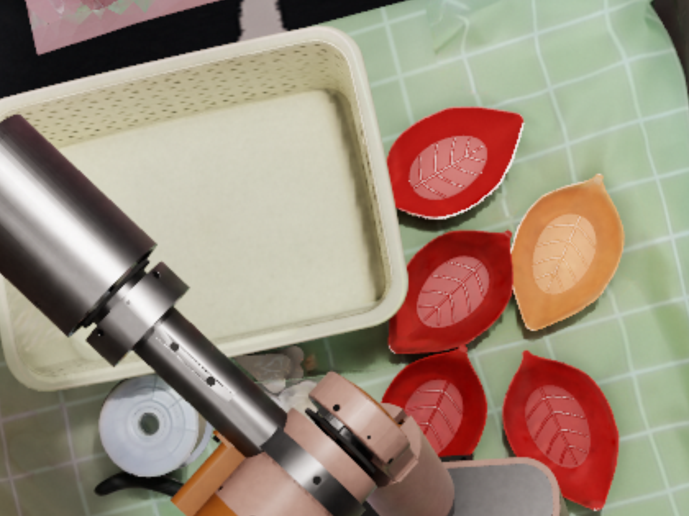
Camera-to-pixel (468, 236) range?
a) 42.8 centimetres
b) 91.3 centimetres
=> b
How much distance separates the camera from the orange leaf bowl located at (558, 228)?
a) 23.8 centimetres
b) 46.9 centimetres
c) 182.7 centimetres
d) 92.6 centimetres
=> d
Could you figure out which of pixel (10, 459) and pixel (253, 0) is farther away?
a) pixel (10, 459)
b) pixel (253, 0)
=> b
